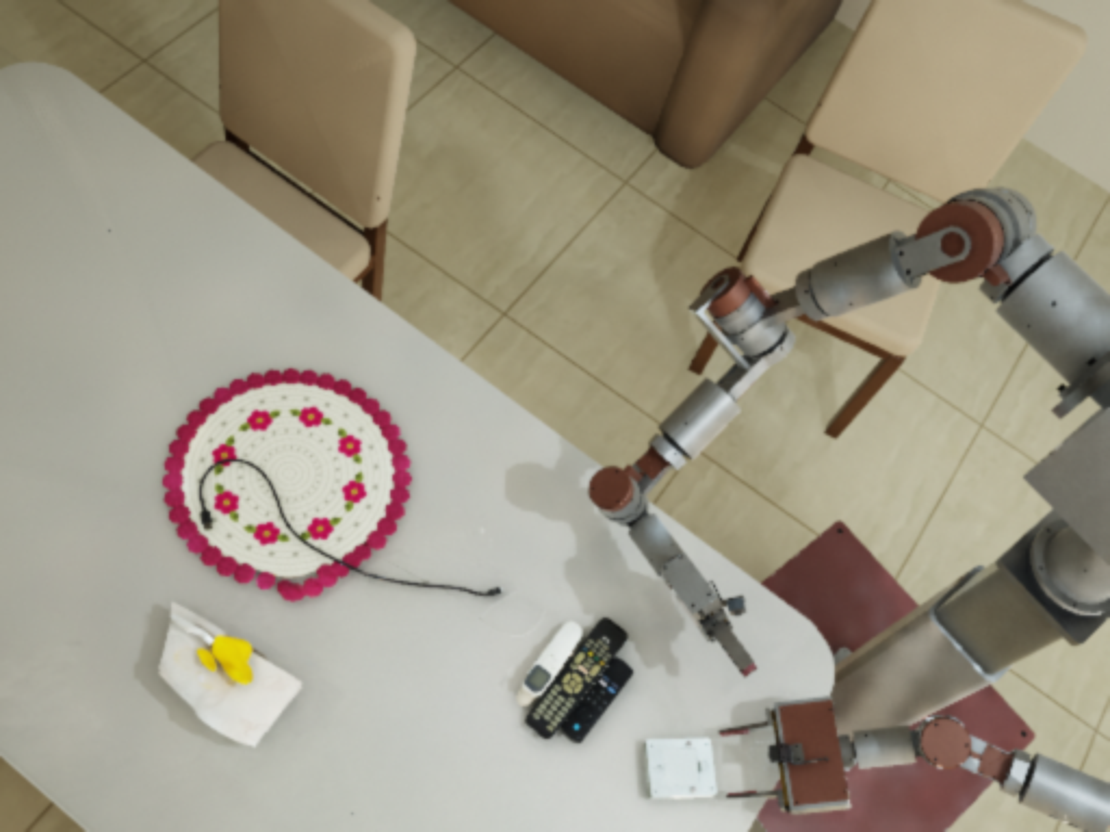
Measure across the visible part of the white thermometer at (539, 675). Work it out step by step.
Real size ≈ 14.8 cm
Endpoints: (520, 705), (574, 624)
Size in pixels = √((574 - 520)² + (705 - 624)²) = 97 px
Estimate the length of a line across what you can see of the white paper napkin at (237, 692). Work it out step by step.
Real size ≈ 18.5 cm
Endpoints: (165, 648), (277, 717)
Size in pixels = √((277 - 165)² + (717 - 648)²) = 132 px
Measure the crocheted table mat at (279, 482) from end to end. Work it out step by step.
Real size ≈ 37.3 cm
Endpoints: (191, 552), (379, 405)
Size in pixels = √((379 - 191)² + (552 - 405)²) = 239 px
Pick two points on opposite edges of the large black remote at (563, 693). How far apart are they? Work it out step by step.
Real size ≈ 21.1 cm
Endpoints: (535, 731), (617, 624)
Size in pixels = √((617 - 535)² + (731 - 624)²) = 135 px
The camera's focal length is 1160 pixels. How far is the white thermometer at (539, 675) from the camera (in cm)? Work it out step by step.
Distance from the camera = focal length × real size / size in pixels = 1160 × 14.8 / 97 = 177.0 cm
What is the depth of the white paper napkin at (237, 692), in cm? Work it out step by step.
Distance from the camera = focal length × real size / size in pixels = 1160 × 18.5 / 132 = 162.6 cm
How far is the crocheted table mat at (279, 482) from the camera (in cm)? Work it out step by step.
Distance from the camera = focal length × real size / size in pixels = 1160 × 37.3 / 239 = 181.0 cm
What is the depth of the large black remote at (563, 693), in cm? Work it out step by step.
Distance from the camera = focal length × real size / size in pixels = 1160 × 21.1 / 135 = 181.3 cm
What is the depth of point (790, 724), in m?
1.680
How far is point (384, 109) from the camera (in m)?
2.099
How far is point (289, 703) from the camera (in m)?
1.669
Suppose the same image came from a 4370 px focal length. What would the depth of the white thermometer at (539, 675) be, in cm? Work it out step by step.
Distance from the camera = focal length × real size / size in pixels = 4370 × 14.8 / 97 = 666.8 cm
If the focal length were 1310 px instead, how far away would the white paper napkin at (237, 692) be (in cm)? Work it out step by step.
Distance from the camera = focal length × real size / size in pixels = 1310 × 18.5 / 132 = 183.6 cm
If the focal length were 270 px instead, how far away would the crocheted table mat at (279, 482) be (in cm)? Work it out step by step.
Distance from the camera = focal length × real size / size in pixels = 270 × 37.3 / 239 = 42.1 cm
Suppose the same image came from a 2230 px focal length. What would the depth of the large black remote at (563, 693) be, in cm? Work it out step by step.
Distance from the camera = focal length × real size / size in pixels = 2230 × 21.1 / 135 = 348.5 cm
